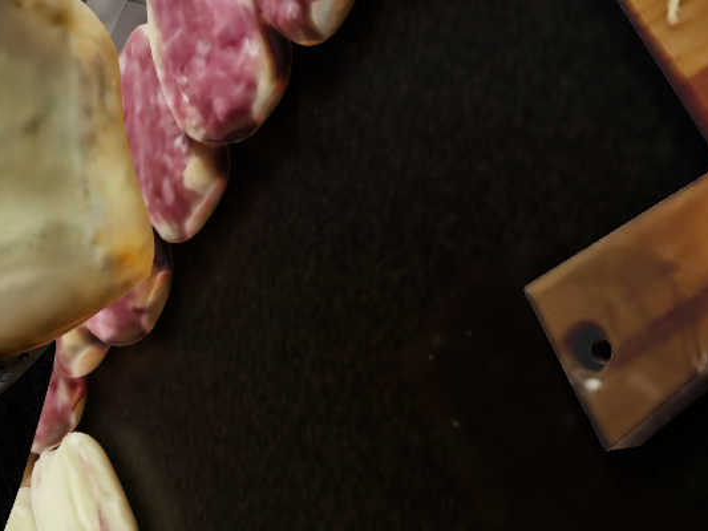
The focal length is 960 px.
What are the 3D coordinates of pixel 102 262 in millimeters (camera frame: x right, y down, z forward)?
(-41, -1, 158)

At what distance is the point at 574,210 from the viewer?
345mm

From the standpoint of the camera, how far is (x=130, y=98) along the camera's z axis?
54.2cm

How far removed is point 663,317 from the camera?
0.292 m

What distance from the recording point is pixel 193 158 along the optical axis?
1.630 ft

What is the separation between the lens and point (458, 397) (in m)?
0.385

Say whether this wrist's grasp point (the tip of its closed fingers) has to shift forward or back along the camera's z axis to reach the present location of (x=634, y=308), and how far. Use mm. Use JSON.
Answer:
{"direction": "forward", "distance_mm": 96}

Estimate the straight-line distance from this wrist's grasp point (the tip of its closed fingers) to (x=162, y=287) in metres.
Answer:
0.351

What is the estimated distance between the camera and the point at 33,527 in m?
0.638

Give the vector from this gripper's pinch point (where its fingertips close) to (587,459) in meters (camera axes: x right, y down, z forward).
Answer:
(0.148, 0.088, 0.132)

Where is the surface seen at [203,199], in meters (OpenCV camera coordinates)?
(-0.079, -0.034, 0.506)

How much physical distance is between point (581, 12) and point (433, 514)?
205 millimetres

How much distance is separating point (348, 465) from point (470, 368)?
0.293 feet

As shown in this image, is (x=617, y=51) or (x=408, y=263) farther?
(x=408, y=263)

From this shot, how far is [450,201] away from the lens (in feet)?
1.289

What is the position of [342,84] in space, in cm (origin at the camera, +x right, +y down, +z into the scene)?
(-0.6, -8.5, 45.1)

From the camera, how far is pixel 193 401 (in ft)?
1.785

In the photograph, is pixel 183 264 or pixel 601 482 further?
pixel 183 264

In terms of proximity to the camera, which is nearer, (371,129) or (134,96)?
(371,129)

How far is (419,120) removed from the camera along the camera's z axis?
409 mm

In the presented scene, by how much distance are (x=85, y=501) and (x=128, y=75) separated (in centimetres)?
25.7

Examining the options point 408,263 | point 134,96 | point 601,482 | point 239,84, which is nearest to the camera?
point 601,482

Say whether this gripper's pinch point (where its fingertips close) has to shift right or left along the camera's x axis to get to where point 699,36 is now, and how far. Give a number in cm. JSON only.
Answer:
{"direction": "right", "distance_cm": 16.9}

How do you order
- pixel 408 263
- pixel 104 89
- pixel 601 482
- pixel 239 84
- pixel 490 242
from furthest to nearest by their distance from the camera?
pixel 239 84
pixel 408 263
pixel 490 242
pixel 601 482
pixel 104 89

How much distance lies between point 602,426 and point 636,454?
0.023 m

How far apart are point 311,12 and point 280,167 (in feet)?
0.293

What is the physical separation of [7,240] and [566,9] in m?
0.246
